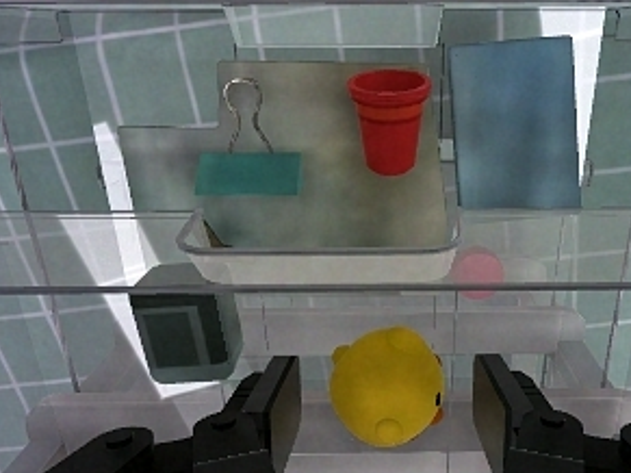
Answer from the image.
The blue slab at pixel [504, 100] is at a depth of 181 mm.
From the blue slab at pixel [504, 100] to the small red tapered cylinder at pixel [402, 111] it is 41 mm.
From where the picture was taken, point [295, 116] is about 200 mm away.
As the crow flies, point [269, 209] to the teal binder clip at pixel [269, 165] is 21 mm.
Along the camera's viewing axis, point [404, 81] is 187 mm out.
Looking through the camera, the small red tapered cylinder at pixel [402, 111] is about 171 mm away.
